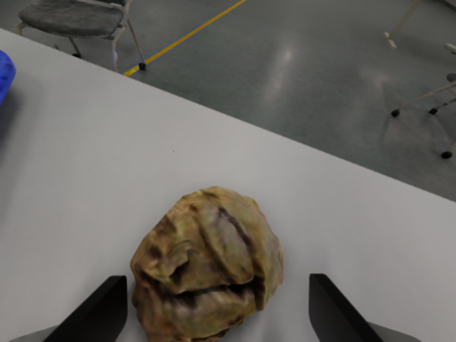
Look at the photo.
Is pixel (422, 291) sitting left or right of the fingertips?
Right
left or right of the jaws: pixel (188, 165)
Left
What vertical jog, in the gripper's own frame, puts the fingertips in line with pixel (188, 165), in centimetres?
Up 5.3cm
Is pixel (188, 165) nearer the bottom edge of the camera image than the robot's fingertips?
No
